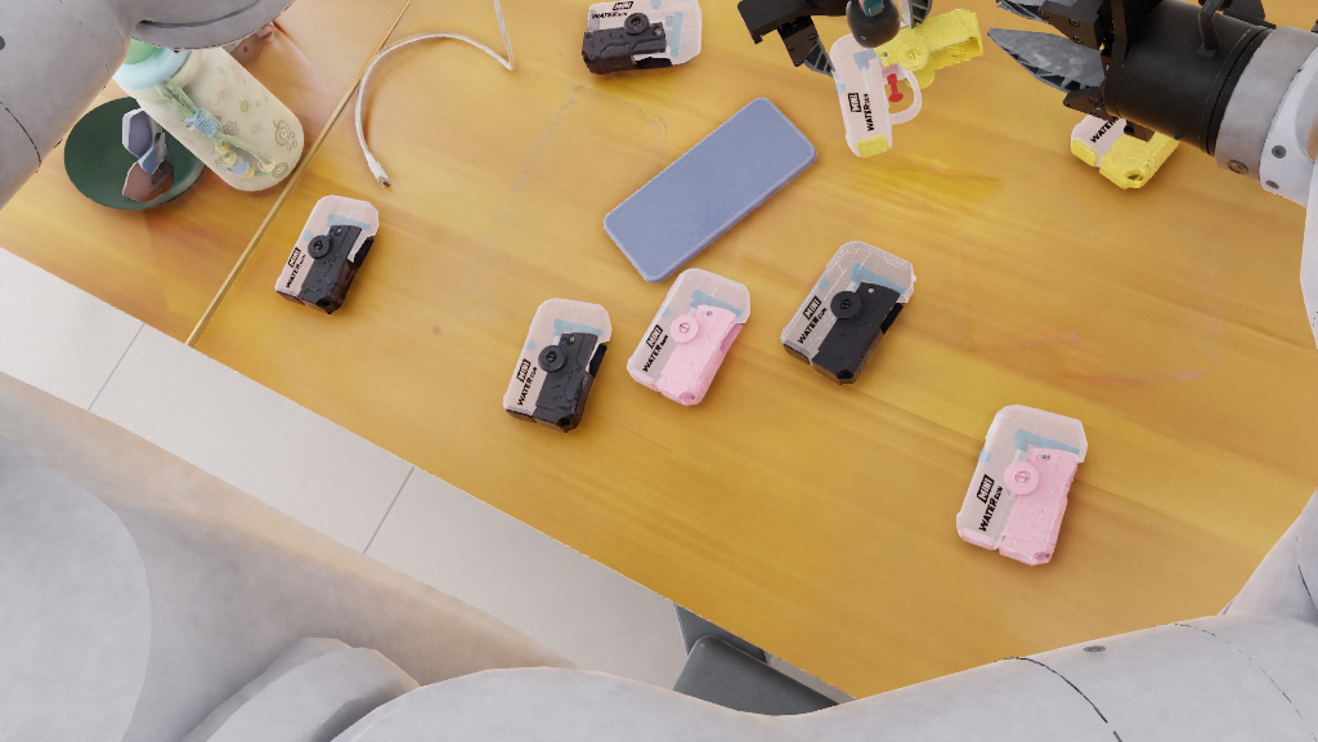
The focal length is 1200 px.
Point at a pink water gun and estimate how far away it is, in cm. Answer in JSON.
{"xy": [695, 321], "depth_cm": 84.2}
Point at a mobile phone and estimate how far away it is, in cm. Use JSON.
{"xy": [740, 186], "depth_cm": 89.4}
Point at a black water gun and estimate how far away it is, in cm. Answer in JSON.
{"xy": [564, 390], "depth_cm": 85.6}
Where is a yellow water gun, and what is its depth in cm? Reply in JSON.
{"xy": [863, 68], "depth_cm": 82.7}
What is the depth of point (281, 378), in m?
0.96
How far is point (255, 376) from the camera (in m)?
0.97
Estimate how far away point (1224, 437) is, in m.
0.74
